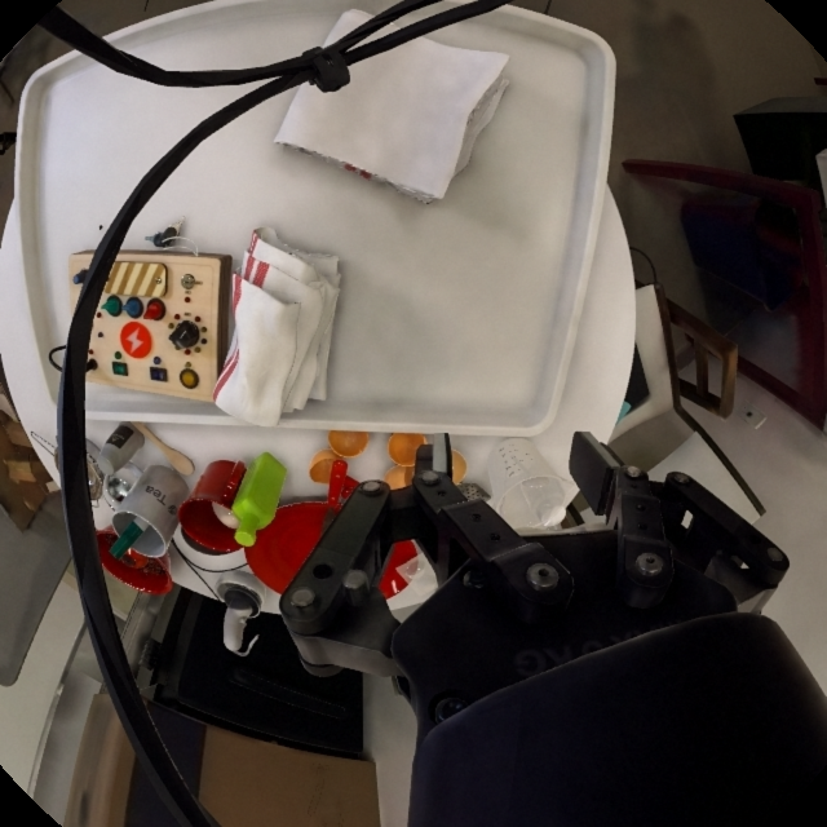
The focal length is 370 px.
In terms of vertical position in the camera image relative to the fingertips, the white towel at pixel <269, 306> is further up.
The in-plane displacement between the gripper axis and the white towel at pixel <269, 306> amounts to 160 millimeters left and 56 millimeters up.
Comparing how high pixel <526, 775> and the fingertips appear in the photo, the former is lower.
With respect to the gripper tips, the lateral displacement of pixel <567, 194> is 96 millimeters right.
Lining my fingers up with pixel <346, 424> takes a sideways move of 124 millimeters left.
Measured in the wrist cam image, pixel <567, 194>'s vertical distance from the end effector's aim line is 168 millimeters up.
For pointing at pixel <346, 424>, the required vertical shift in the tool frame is down.
